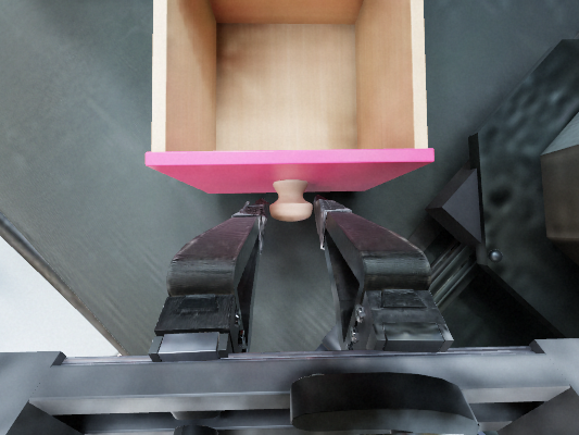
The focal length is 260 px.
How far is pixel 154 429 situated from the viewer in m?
0.072

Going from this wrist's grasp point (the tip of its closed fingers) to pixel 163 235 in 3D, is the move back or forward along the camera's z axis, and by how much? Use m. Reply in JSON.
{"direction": "forward", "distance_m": 0.045}

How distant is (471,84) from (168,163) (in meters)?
0.237

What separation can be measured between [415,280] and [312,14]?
0.632 feet

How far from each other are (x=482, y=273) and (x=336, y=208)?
157 millimetres

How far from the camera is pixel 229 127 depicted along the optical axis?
0.607 feet

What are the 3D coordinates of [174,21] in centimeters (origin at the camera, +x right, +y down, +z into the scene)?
(-5.0, -8.6, 11.3)

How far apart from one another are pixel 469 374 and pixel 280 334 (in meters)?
0.154

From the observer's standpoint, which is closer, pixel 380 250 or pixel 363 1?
pixel 380 250

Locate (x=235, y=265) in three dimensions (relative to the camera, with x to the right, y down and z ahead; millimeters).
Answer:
(-16, 14, 76)

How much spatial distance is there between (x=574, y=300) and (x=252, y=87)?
0.252 m

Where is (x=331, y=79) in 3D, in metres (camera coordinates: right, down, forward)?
(0.030, -0.100, 0.188)

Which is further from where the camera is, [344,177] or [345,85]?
[345,85]

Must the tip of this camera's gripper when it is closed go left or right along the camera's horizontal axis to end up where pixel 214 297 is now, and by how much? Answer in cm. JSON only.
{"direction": "left", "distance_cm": 2.2}

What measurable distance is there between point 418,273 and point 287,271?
13.2cm

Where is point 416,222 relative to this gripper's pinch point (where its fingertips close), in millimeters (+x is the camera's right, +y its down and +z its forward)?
(98, 12, 51)

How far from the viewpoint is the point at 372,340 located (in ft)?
0.225

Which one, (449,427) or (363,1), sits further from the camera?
(363,1)

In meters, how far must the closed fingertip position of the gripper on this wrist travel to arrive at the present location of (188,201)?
0.091

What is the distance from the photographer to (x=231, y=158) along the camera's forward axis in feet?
0.331

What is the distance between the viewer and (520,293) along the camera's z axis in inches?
6.42

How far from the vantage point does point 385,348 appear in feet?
0.218

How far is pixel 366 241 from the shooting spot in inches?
3.35

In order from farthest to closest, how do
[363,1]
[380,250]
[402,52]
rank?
[363,1] > [402,52] > [380,250]

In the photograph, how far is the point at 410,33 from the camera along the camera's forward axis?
10.9 cm

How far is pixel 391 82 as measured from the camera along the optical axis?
0.420 ft

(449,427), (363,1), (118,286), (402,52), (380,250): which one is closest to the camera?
(449,427)
